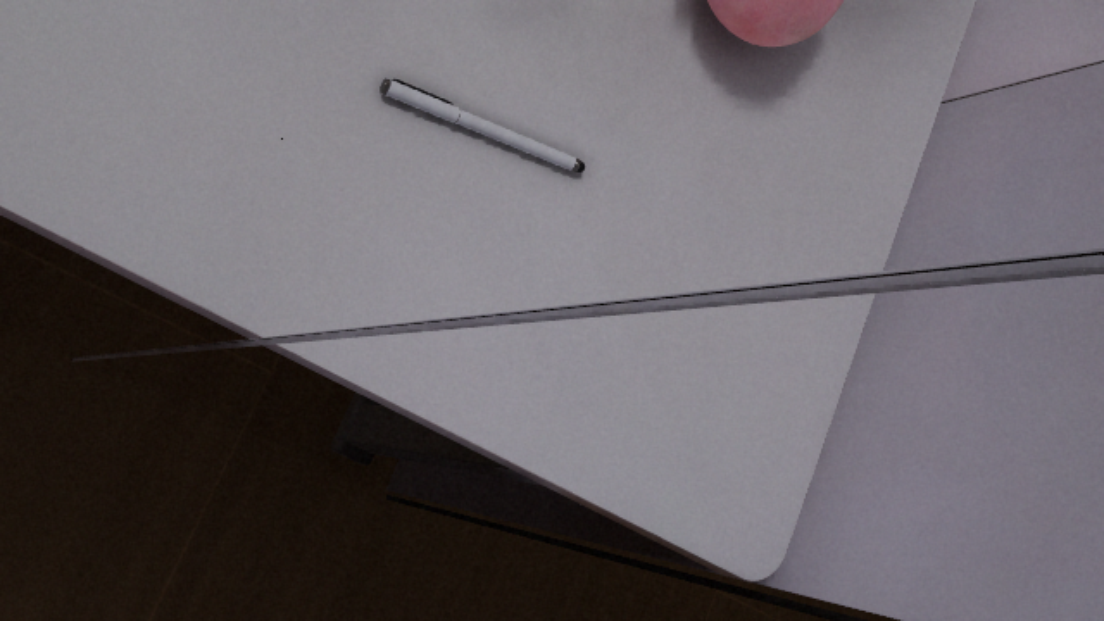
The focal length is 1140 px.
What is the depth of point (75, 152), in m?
0.571
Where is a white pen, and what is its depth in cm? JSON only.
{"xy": [409, 90], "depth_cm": 65.3}
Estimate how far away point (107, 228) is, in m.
0.577
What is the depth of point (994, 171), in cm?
80.3
